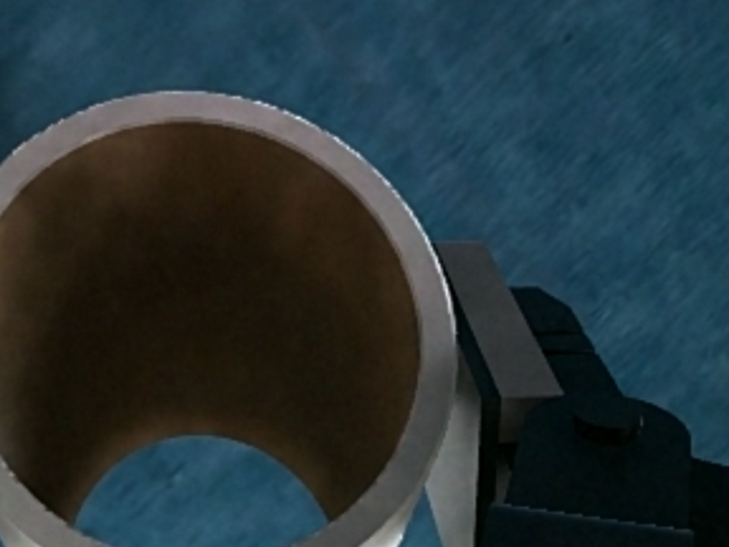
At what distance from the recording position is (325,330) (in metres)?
0.171

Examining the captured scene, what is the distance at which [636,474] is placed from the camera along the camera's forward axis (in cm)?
11.1

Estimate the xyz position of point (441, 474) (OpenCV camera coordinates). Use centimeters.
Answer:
(0.7, 1.8, 14.3)

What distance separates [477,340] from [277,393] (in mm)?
73

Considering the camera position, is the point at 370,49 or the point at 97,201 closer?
the point at 97,201

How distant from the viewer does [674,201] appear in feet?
1.163

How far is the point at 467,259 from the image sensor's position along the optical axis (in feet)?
0.492

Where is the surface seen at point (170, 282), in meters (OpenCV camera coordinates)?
(-0.022, 0.001, 0.174)

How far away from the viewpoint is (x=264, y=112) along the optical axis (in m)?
0.141

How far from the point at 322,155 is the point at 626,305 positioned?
0.793 ft

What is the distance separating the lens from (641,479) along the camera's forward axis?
0.110 metres

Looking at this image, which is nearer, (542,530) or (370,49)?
(542,530)

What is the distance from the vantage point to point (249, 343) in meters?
0.190

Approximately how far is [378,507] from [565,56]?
0.197 m

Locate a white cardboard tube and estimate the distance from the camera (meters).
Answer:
(229, 284), 0.175 meters

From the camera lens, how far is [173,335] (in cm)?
19.0

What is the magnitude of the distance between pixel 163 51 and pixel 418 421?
0.149 m
